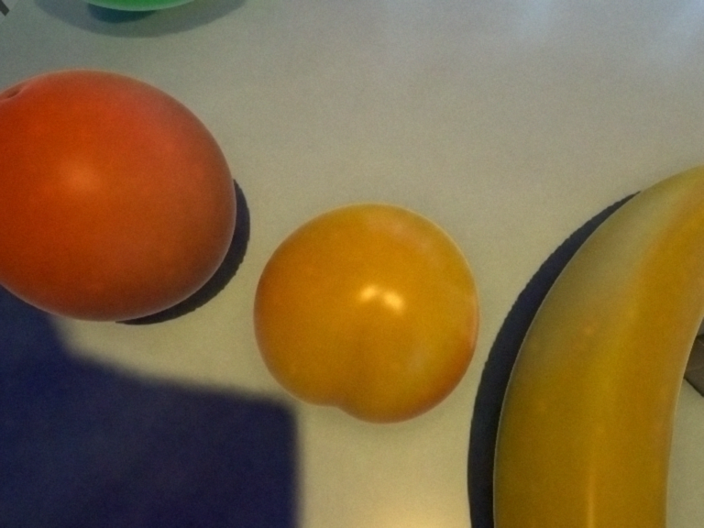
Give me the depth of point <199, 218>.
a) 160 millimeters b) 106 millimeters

b

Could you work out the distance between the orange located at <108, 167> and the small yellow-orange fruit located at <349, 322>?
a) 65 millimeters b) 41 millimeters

a

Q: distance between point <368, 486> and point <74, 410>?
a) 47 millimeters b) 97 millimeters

b

